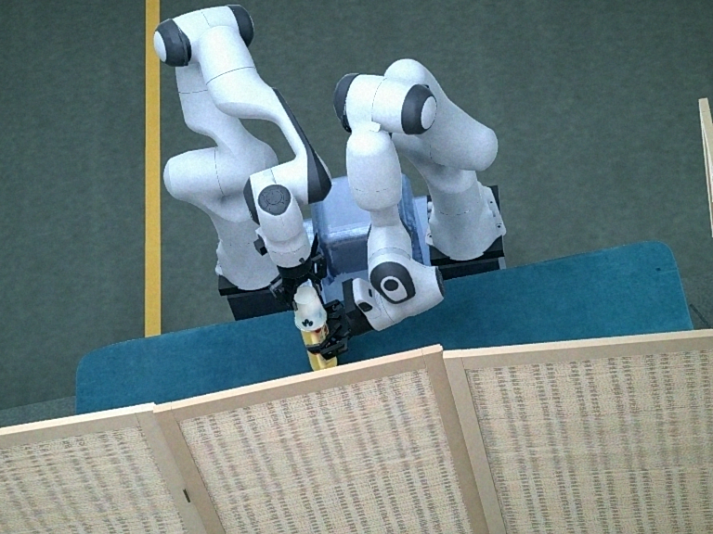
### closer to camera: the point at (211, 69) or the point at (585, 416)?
The closer one is the point at (585, 416).

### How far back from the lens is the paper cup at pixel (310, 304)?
Close to 14.7ft.

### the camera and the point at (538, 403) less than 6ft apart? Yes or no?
No

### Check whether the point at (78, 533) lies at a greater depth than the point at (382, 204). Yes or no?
No

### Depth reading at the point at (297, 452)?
Maybe 11.6ft.

